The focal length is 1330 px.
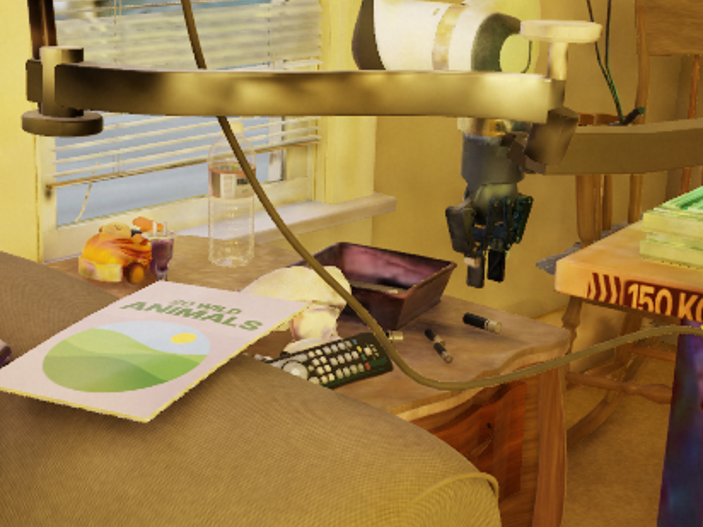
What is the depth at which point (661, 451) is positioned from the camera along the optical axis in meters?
2.67

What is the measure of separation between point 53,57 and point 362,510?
0.40 m

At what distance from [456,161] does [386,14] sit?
1.18m

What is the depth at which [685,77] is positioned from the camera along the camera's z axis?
10.350 feet

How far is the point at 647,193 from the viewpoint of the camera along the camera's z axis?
10.434 ft

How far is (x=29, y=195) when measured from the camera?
6.003 feet

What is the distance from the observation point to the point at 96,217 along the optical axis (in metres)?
2.02

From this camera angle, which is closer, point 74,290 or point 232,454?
point 232,454

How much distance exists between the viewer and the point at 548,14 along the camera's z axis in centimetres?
270.0

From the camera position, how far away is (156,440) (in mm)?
939

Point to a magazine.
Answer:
[181,333]

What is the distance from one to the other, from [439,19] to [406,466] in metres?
0.62

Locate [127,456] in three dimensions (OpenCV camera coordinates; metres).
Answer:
(-0.158, 0.136, 0.936)

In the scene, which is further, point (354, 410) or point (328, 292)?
point (328, 292)

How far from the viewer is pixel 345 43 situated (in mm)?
2240

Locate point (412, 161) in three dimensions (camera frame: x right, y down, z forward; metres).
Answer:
(0.113, -0.191, 2.479)

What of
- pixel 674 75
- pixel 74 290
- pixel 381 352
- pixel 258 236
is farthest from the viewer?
pixel 674 75

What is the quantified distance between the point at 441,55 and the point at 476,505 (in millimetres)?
588
